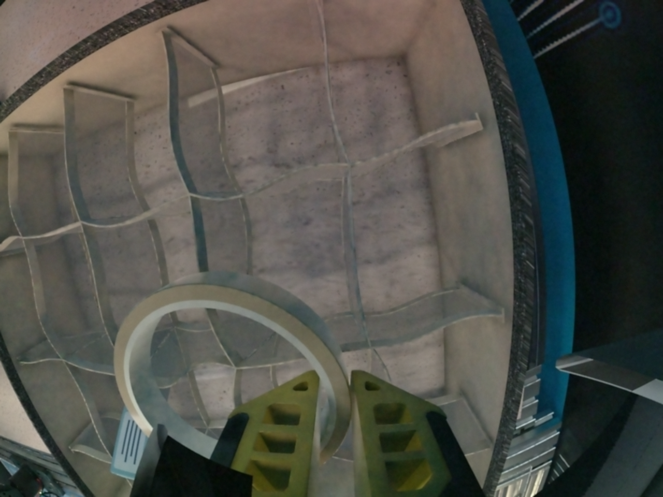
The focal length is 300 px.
is the pale ring at [215, 288] more distant from the lens than the point at [644, 273] no
Looking at this photo, what's the depth of the point at [602, 181]? Answer in a sentence. It's about 15.2cm away.
What's the z-distance of the point at [134, 473] from the camera? Answer in a sentence. I'd say 12.2cm.
which is deeper the point at [532, 113] or the point at [629, 90]
Tell me briefly. The point at [532, 113], I'd say.
Taking depth into account, what's the distance between the point at [644, 273] and the pale ring at [215, 288]? Tell me briefly. ~24.8cm
Say the depth of the point at [421, 232]. Tell me briefly. Maybe 19.7cm.
Say whether the point at [317, 258] is located less than 40cm from the camera that shot this. yes
Between the point at [629, 90] and the point at [532, 113], how far is it? Answer in a sentence. That's roughly 11.1cm.
